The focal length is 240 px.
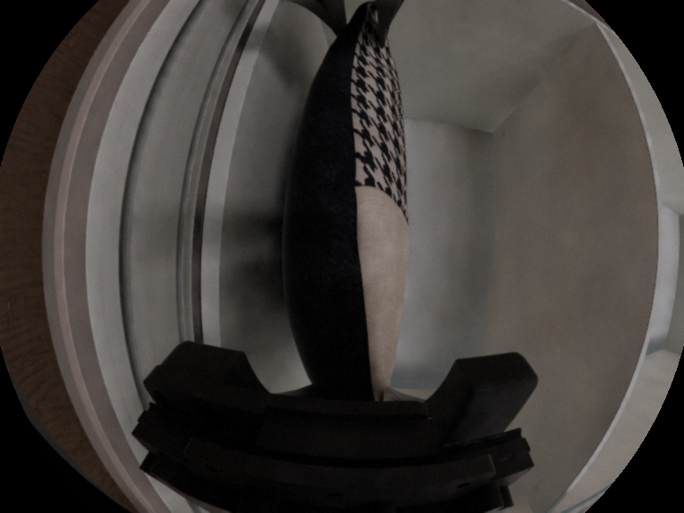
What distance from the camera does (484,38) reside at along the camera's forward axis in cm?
23.2

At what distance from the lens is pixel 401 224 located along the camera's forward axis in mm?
177

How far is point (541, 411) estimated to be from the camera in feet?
0.818

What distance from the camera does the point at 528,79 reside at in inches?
11.21

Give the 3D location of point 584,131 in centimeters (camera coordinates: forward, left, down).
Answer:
(19.9, -36.6, -18.9)

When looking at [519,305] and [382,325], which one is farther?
[519,305]

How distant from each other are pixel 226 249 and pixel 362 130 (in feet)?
0.414

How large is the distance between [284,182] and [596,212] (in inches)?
16.55

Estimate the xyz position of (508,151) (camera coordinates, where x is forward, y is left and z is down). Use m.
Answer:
(0.465, -0.410, -0.258)

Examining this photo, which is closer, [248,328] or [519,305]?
[248,328]

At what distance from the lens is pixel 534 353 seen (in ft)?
1.054

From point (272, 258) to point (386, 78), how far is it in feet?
0.695

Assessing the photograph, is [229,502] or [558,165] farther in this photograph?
[558,165]

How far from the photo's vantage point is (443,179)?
0.572 meters

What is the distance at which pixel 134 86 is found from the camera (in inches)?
2.61

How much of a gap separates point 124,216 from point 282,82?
0.201 metres

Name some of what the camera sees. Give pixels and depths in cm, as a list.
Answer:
- patchwork cushion (335,293): 13.4 cm

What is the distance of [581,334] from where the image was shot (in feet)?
0.705
